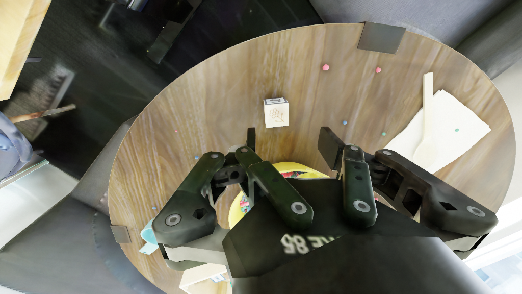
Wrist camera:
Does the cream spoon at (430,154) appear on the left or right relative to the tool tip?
right

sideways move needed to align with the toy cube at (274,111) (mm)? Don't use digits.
four millimetres to the left

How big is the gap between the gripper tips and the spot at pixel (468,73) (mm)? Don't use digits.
two hundred seventy-seven millimetres

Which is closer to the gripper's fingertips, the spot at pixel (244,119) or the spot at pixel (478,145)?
the spot at pixel (244,119)

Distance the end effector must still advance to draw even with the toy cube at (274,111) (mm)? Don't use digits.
sixty-eight millimetres

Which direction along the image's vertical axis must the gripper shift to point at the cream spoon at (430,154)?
down

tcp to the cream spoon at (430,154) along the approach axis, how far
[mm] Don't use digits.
eighty-eight millimetres

